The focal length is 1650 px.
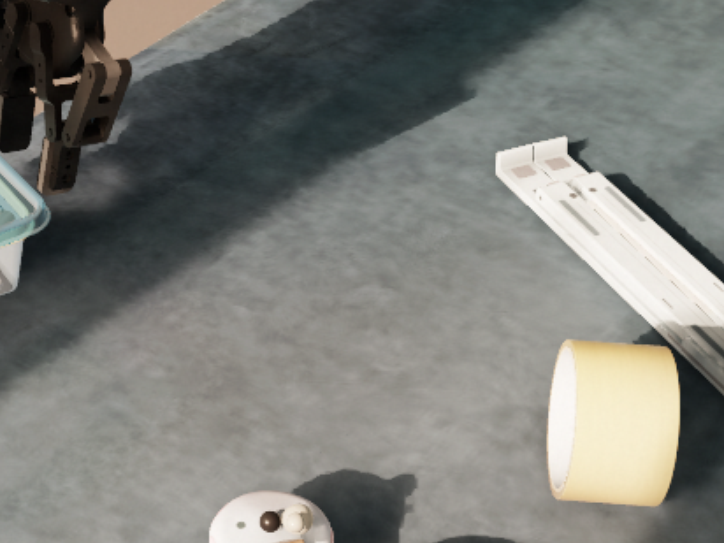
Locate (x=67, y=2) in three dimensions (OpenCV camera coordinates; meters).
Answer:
(-0.161, -0.147, 0.896)

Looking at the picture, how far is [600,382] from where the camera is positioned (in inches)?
35.04

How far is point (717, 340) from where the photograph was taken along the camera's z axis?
3.398 ft

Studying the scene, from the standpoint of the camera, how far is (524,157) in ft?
3.90

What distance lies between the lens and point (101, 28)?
0.91m

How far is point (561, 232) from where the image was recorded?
44.60 inches

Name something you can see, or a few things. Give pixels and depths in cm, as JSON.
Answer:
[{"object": "yellow tape roll", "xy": [628, 383], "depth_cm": 89.1}, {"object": "white folded stand", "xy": [596, 229], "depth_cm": 111.8}]

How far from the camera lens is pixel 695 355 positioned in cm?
103.3

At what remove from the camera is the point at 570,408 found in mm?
966

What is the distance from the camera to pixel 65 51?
0.91m

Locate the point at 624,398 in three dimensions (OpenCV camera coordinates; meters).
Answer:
(0.139, 0.068, 0.887)
